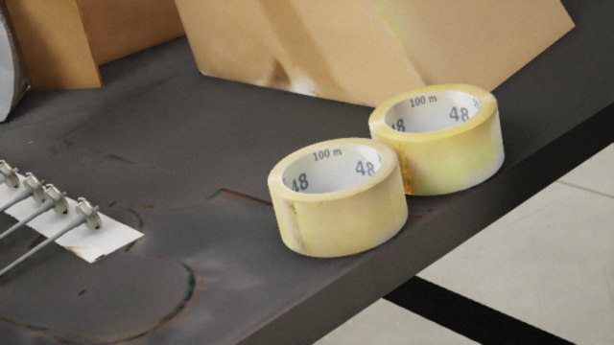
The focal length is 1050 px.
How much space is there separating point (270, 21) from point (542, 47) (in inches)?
10.90

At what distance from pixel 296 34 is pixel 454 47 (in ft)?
0.528

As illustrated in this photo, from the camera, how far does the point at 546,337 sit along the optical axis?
4.928 feet

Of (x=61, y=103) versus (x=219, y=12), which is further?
(x=61, y=103)

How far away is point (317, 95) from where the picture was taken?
1.078 meters

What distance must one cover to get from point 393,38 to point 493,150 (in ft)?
0.523

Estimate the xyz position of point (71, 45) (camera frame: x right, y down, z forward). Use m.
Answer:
(-0.276, -0.149, 1.230)

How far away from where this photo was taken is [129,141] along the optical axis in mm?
1081

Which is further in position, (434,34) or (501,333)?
(501,333)

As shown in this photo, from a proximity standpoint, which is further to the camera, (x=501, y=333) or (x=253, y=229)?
(x=501, y=333)

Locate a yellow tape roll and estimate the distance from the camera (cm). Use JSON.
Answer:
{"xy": [460, 137], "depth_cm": 82.3}

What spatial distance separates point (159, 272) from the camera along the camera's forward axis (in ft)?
2.722

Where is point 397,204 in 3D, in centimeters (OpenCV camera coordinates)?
(6.9, 2.5, 80.1)

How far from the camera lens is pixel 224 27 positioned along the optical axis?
1.131 meters

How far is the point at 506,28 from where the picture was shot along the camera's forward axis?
40.73 inches

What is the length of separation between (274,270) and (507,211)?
0.686 ft

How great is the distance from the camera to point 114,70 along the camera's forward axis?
129.0cm

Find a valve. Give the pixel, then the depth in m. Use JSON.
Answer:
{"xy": [90, 213], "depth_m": 0.896}

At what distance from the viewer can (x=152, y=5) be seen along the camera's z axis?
1323 mm
